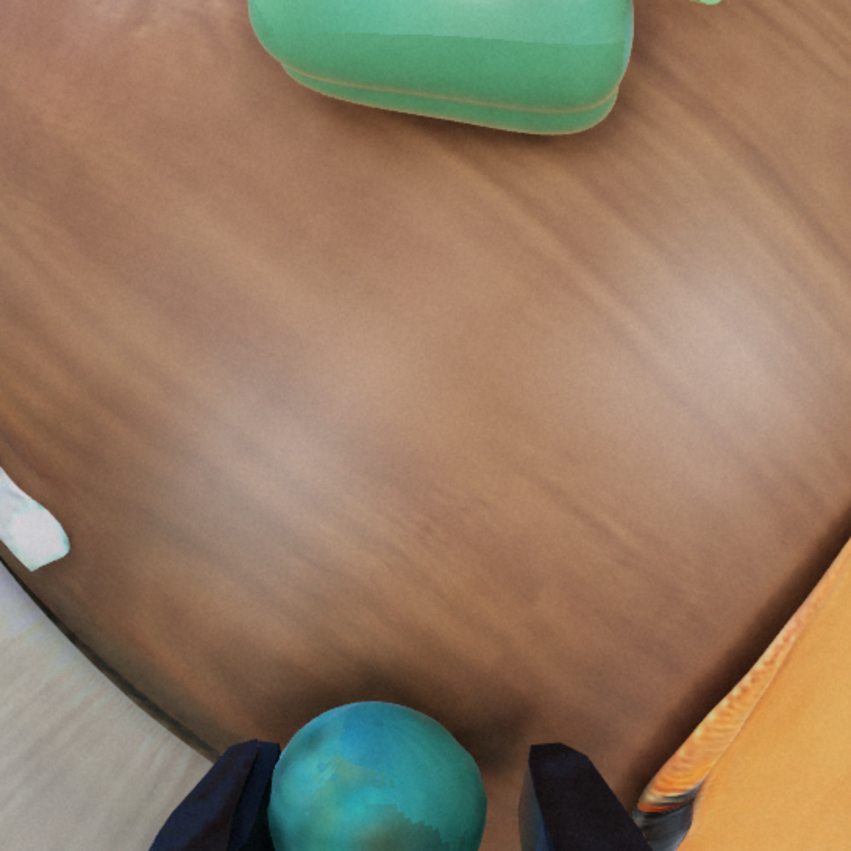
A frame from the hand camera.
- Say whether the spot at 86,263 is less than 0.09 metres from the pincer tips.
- no
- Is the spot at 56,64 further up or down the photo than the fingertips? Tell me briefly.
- The spot at 56,64 is further up in the photo.
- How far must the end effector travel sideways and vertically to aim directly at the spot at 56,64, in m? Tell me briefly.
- Shift 0.085 metres left and 0.168 metres up.
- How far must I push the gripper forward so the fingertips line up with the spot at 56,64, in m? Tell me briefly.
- 0.006 metres or so.
